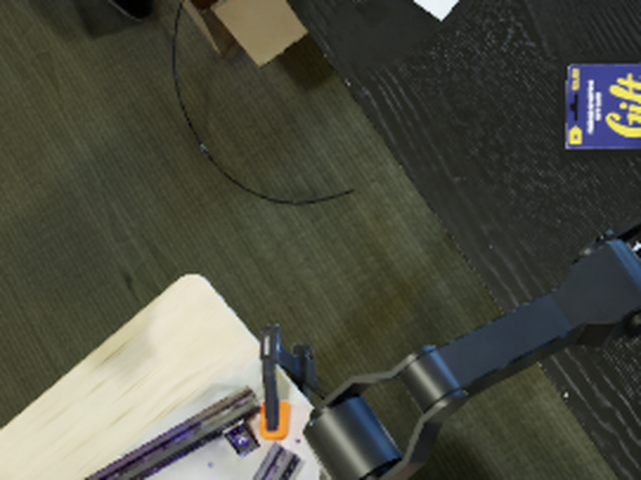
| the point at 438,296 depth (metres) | 2.9 |
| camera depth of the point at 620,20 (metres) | 2.1 |
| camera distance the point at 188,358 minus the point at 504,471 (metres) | -0.7 |
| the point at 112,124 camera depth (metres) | 3.0 |
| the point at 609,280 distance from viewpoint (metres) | 1.7 |
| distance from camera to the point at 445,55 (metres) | 2.2 |
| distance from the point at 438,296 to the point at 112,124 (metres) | 0.6 |
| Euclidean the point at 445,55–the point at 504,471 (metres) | 0.8 |
